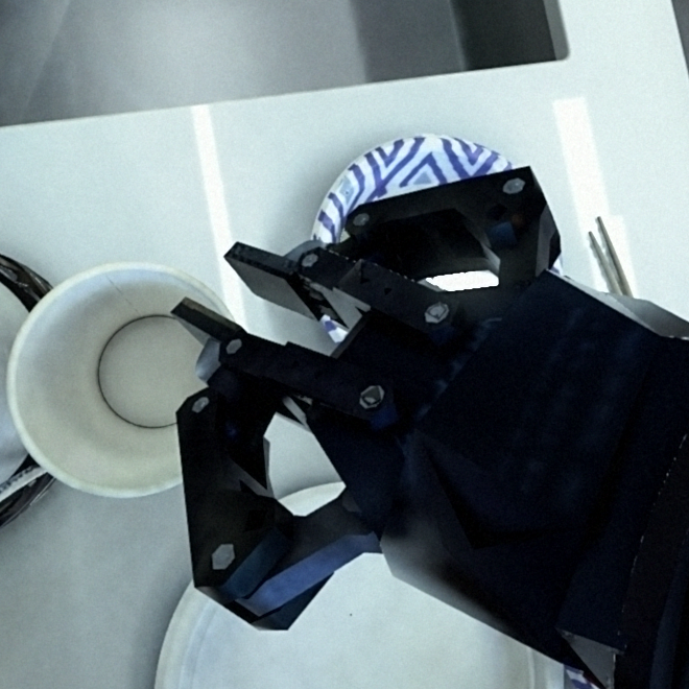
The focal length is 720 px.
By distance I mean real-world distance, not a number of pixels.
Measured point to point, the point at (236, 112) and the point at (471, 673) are 36.1 cm apart.
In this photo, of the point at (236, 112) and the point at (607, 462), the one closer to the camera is the point at (607, 462).
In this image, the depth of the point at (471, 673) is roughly 44.4 cm.
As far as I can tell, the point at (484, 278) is 42.4 cm from the camera.
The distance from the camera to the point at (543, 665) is 42.9 cm.
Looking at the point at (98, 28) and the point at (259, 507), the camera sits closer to the point at (259, 507).
